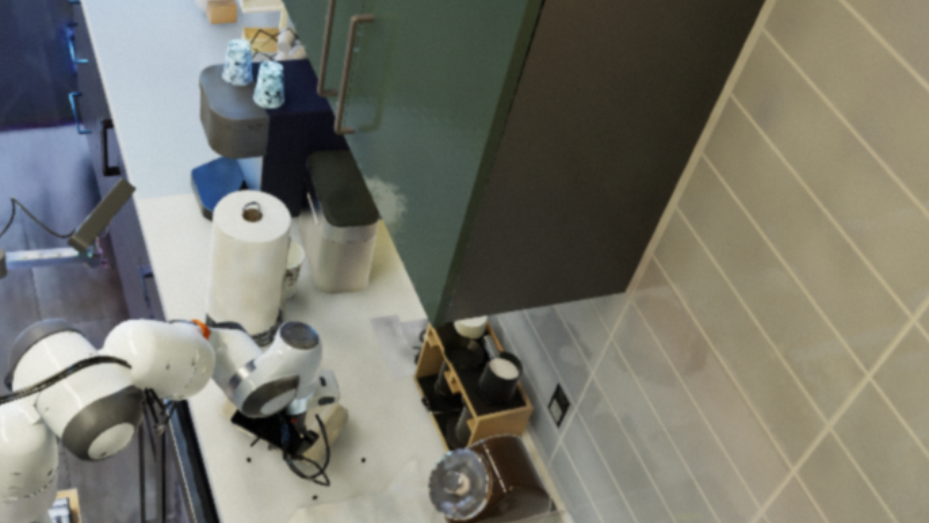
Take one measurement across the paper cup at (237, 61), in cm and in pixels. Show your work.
Physical size ≈ 9.7 cm
Endpoints: (237, 39), (237, 85)
Apparent size = 85 - 39 = 46 px
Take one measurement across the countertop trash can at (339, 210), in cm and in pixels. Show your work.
Physical size ≈ 32.5 cm
Endpoints: (330, 293), (347, 150)
Apparent size = √((347 - 330)² + (293 - 150)²) = 144 px
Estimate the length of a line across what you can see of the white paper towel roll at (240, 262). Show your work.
Physical size ≈ 15.1 cm
Endpoints: (210, 261), (286, 264)
Apparent size = √((286 - 210)² + (264 - 261)²) = 76 px
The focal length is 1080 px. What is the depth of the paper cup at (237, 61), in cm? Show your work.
Depth = focal length · physical size / apparent size = 1080 · 9.7 / 46 = 227.7 cm
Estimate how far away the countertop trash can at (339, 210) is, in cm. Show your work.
Depth = focal length · physical size / apparent size = 1080 · 32.5 / 144 = 243.8 cm
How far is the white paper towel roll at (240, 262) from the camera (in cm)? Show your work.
Depth = focal length · physical size / apparent size = 1080 · 15.1 / 76 = 214.6 cm
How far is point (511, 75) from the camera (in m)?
1.274
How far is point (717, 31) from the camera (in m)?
1.344
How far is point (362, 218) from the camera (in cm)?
229.6
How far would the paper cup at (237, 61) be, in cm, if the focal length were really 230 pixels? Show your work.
Depth = focal length · physical size / apparent size = 230 · 9.7 / 46 = 48.5 cm
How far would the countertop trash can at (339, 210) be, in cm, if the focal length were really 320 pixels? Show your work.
Depth = focal length · physical size / apparent size = 320 · 32.5 / 144 = 72.2 cm
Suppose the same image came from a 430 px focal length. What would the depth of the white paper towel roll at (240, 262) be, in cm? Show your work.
Depth = focal length · physical size / apparent size = 430 · 15.1 / 76 = 85.4 cm
